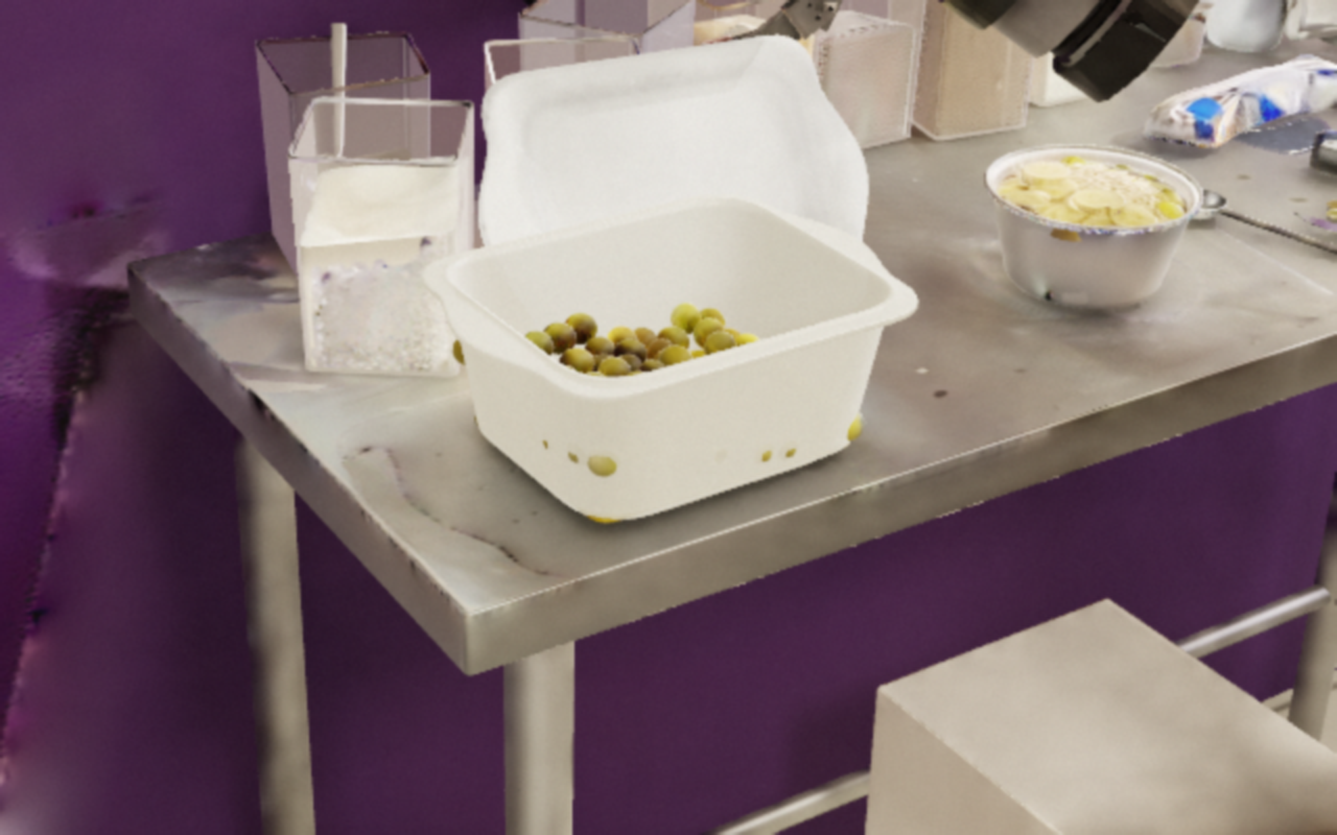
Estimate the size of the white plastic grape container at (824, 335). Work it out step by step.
Real size ≈ 24.3 cm
Edge pixels: (474, 404), (914, 294)
Size in the image = √((914 − 474)² + (404 − 294)²) = 454 px
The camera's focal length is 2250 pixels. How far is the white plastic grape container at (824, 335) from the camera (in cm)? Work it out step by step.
Depth = focal length × real size ÷ size in the image = 2250 × 24.3 ÷ 454 = 120.4 cm
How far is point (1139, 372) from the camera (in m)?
1.337
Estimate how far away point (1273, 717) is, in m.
1.793
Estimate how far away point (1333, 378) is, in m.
1.410
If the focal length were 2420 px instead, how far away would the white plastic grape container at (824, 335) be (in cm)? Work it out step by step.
Depth = focal length × real size ÷ size in the image = 2420 × 24.3 ÷ 454 = 129.5 cm
